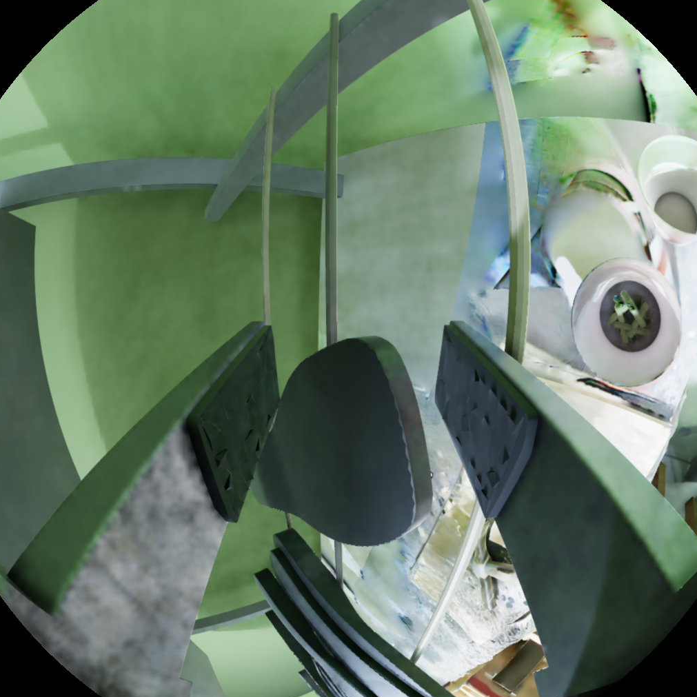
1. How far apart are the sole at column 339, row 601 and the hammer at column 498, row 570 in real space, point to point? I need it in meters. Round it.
0.25 meters.
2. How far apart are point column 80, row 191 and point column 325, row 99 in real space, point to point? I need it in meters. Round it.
0.39 meters.
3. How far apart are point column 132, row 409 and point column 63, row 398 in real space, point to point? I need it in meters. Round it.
0.19 meters.
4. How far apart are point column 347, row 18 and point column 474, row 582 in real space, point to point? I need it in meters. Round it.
0.61 meters.
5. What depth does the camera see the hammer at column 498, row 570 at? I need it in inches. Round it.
10 inches.
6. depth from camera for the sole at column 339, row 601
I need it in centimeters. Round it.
15 centimeters.
